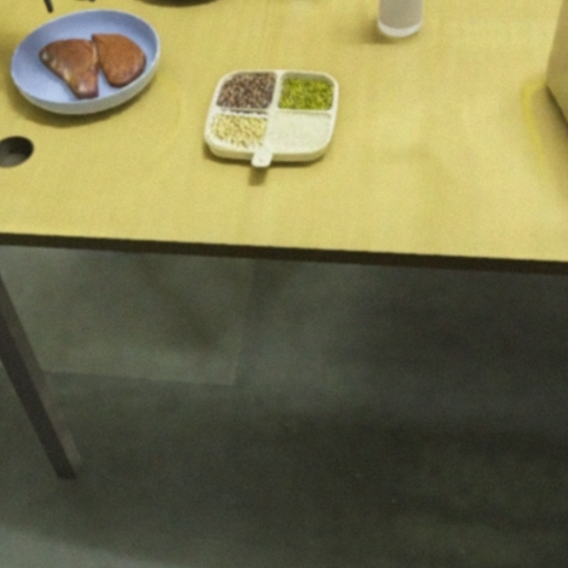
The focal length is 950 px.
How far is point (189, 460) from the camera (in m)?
1.782
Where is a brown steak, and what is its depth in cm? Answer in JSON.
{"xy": [72, 59], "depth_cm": 132.5}
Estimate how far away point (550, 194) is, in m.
1.105
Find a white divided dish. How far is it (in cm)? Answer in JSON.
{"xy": [253, 155], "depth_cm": 118.3}
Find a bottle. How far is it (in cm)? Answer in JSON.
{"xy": [407, 7], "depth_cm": 127.8}
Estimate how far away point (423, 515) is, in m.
1.664
